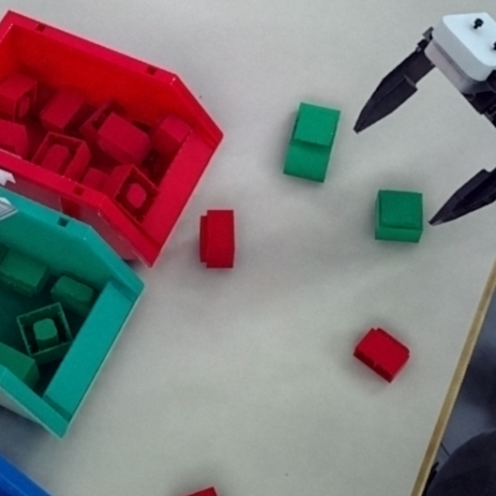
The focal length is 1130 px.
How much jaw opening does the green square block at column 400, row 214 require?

3.3 cm

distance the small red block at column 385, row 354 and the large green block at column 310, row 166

15.3 cm

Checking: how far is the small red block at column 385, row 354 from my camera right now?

75.0 cm

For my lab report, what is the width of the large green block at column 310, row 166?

3.1 cm

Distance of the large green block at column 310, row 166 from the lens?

82.9 cm

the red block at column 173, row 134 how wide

2.3 cm

